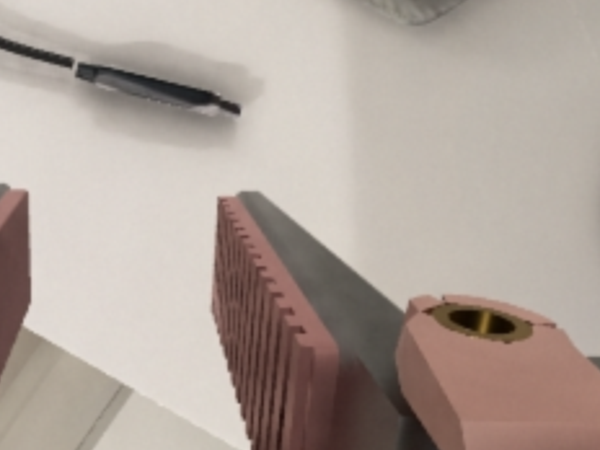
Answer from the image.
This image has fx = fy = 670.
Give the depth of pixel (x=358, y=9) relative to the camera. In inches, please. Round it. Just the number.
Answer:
10
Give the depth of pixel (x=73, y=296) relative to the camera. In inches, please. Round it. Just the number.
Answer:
9
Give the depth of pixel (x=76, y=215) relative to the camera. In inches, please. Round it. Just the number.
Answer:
9
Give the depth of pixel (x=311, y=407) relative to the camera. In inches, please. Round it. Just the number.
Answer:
2
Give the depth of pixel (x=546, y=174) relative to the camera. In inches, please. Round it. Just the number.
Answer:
12
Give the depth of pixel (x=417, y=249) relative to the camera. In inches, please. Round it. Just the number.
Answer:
11
